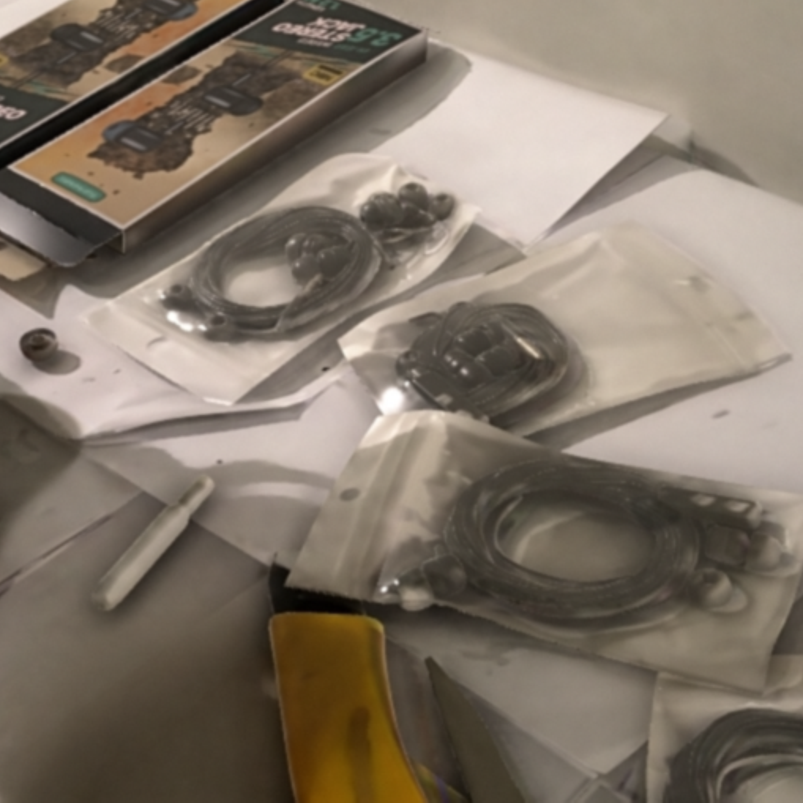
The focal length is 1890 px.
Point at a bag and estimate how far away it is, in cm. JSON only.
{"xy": [595, 578], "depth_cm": 54.9}
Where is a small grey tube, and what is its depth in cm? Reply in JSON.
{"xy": [114, 579], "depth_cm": 56.8}
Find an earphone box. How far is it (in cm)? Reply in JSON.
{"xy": [221, 134], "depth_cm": 75.7}
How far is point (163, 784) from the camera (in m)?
0.515
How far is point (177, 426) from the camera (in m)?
0.638
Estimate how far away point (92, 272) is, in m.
0.717
